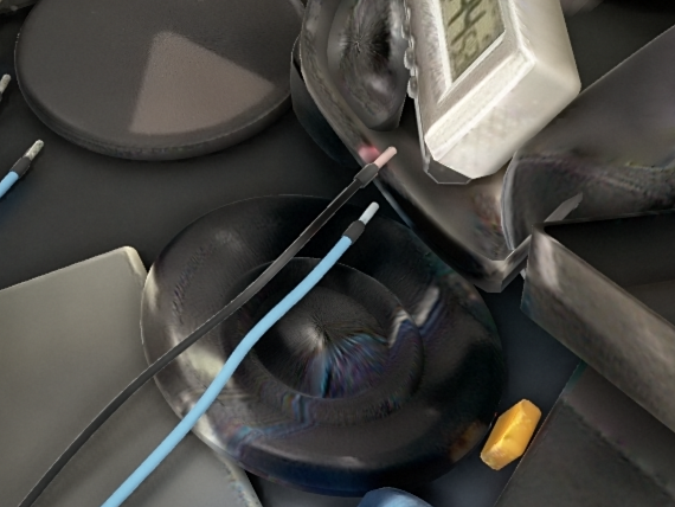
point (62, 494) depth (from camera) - 380 mm
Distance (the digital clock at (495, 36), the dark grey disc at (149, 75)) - 130 mm
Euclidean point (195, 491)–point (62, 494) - 35 mm
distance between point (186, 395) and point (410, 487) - 66 mm
